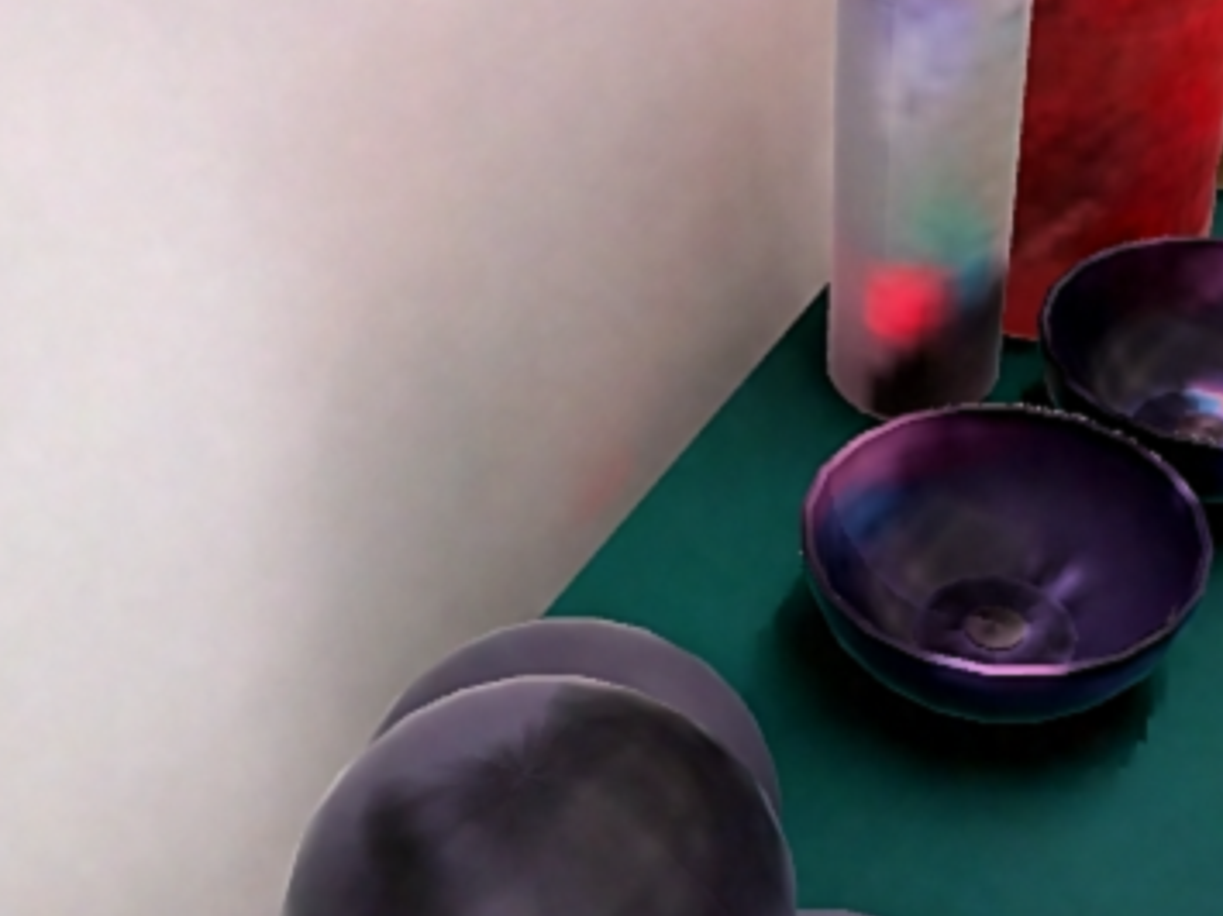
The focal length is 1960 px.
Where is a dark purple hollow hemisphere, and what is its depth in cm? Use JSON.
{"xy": [993, 501], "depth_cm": 40.6}
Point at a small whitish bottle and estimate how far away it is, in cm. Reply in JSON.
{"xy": [900, 101], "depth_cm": 39.1}
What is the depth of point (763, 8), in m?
0.475
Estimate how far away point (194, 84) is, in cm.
30.0
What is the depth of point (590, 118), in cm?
41.4
